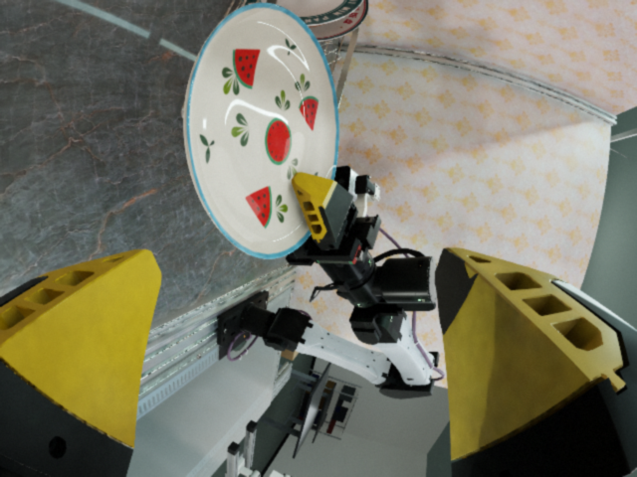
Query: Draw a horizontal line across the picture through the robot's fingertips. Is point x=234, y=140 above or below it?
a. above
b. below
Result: a
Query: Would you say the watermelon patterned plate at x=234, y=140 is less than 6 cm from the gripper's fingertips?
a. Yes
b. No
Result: b
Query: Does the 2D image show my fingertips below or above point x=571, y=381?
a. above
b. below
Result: a
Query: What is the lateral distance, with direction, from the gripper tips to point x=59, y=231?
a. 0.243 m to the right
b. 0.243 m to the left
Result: b
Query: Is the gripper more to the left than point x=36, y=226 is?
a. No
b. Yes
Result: a
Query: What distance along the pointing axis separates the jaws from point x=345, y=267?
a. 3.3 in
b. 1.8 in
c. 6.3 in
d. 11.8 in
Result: c
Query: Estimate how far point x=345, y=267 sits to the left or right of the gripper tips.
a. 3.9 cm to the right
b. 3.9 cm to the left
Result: a
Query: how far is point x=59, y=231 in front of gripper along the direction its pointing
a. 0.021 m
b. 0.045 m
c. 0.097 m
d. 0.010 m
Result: c
